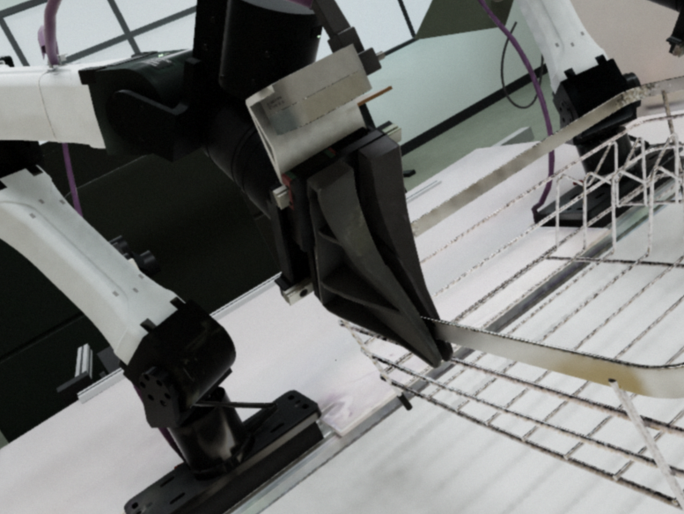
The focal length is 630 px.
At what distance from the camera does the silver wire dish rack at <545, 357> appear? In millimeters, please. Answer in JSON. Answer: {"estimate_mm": 269}
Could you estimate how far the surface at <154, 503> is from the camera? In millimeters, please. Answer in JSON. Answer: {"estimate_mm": 569}
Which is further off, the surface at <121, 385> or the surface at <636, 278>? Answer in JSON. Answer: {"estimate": "surface at <121, 385>"}
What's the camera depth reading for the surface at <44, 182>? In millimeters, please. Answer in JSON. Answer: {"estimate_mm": 561}
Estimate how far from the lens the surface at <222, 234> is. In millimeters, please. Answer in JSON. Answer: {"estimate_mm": 1777}
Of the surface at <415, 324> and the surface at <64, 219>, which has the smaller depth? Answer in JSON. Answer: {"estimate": "surface at <415, 324>"}
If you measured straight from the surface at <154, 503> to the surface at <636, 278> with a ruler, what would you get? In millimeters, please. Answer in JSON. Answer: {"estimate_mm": 516}
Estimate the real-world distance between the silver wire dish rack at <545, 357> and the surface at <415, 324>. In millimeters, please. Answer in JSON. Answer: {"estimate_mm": 85}
